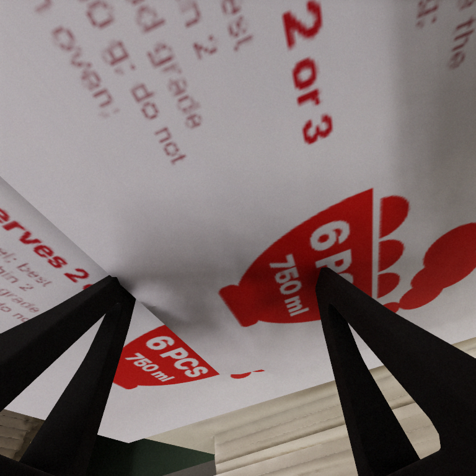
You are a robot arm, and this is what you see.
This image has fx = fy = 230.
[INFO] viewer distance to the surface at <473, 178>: 8.2 cm
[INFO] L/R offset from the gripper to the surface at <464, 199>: right 9.2 cm
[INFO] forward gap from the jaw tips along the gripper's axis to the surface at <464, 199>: 0.8 cm
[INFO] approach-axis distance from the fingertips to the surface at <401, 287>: 0.9 cm
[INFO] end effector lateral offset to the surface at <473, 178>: right 9.0 cm
